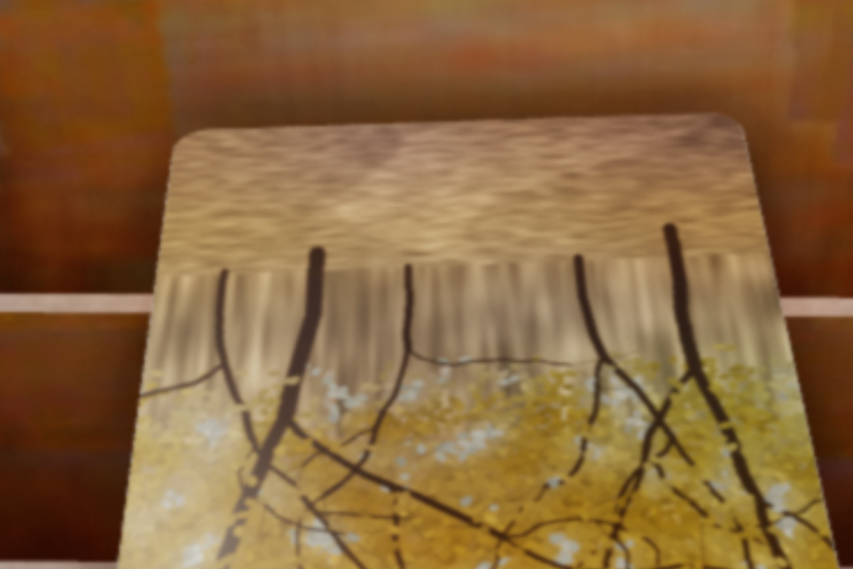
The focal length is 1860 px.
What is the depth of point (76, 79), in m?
0.180
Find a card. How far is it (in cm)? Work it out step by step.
Location: (416, 489)
Edges: (117, 566), (829, 523)
Apparent span = √((829 - 117)² + (566 - 523)²) = 713 px
Real span ≈ 5.4 cm
Distance from the camera = focal length · real span / apparent span = 1860 · 5.4 / 713 = 14.1 cm
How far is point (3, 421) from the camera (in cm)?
16.9
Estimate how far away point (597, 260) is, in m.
0.164
